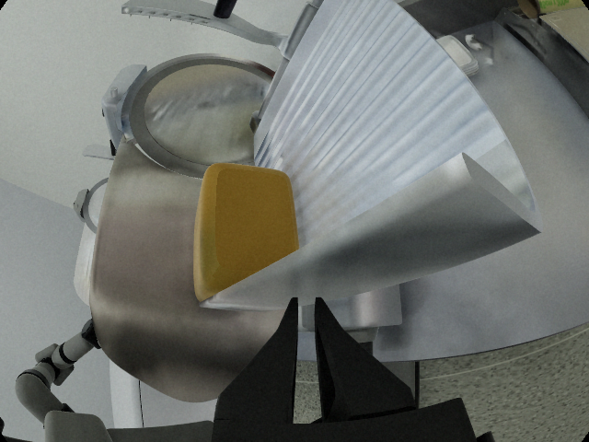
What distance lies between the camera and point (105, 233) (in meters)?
0.24

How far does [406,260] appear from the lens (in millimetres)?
64

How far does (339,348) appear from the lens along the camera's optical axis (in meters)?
0.08

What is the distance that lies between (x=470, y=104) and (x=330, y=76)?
0.13m

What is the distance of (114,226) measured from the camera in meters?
0.25

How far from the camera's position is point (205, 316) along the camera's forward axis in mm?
254

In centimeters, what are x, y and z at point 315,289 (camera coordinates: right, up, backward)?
(0.9, -3.0, -10.7)

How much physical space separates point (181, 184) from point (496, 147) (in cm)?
32.5

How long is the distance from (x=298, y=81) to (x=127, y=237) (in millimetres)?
259

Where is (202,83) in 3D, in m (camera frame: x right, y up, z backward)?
(-0.167, 0.251, -0.387)

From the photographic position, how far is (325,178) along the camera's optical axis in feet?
0.61

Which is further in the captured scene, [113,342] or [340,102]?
[113,342]

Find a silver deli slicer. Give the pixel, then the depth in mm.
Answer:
(377, 170), 134 mm

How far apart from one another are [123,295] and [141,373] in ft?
0.29

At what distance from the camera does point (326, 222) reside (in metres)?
0.18

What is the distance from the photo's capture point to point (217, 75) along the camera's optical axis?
1.338 ft

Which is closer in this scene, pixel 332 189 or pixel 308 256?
pixel 308 256

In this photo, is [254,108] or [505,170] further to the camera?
[254,108]
